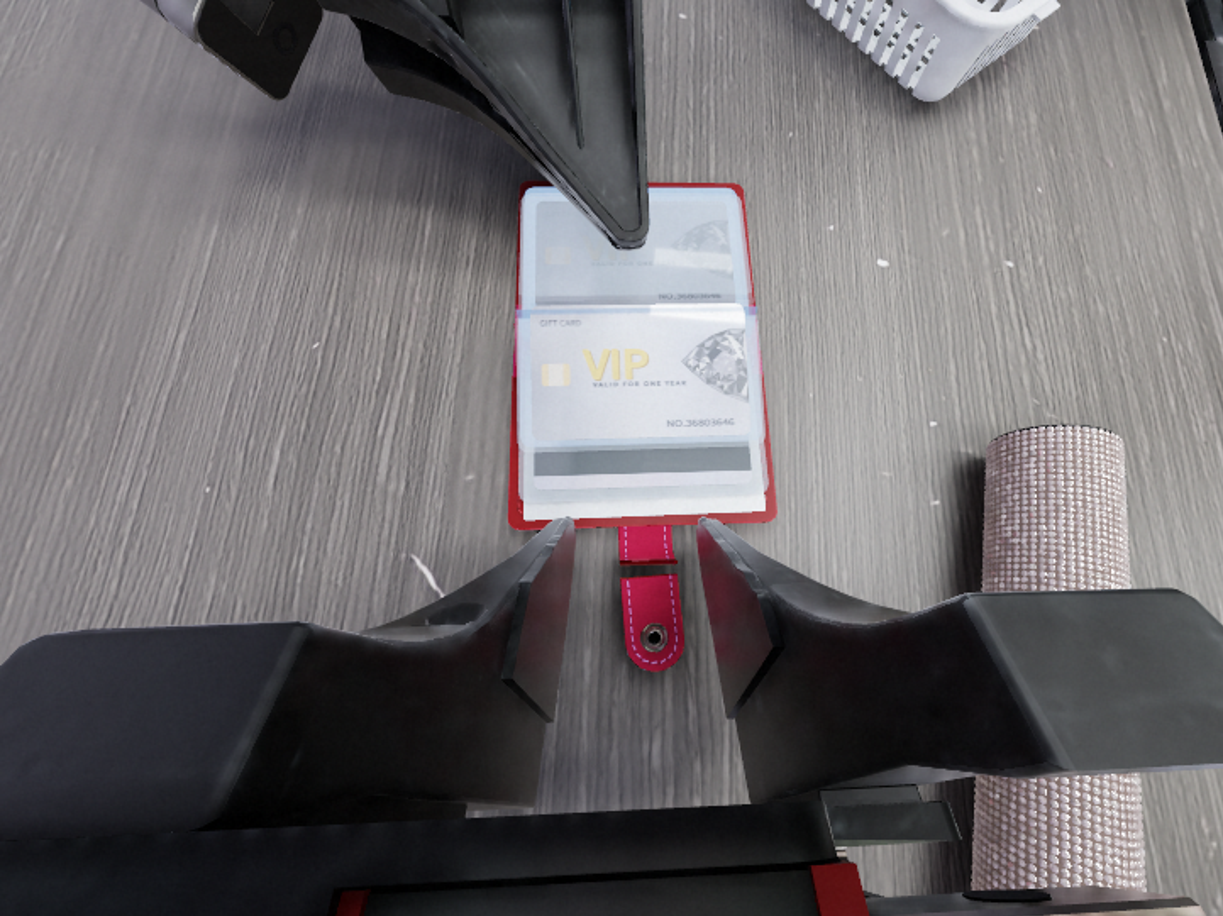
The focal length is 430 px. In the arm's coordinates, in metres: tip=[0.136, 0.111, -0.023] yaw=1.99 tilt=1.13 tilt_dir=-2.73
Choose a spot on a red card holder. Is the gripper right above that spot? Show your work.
Red card holder: pixel (680, 405)
Spot straight below the gripper: (633, 523)
Offset right in the picture ≈ 0.020 m
Offset up in the picture ≈ 0.045 m
Picture right, in the arm's axes = (cos(yaw), sin(yaw)) = (cos(1.99), sin(1.99)) = (-0.407, 0.913)
Picture up, in the arm's axes = (-sin(yaw), cos(yaw)) = (-0.913, -0.407)
Move = offset right * picture right + offset up * picture up = 0.020 * (-0.407, 0.913) + 0.045 * (-0.913, -0.407) = (-0.049, 0.000) m
Target = tip + move = (0.136, 0.111) + (-0.049, 0.000) = (0.087, 0.111) m
Distance to move = sqrt((-0.049)^2 + 0.000^2) = 0.049 m
Lined up (within 0.02 m)? 0.049 >= 0.02, so no
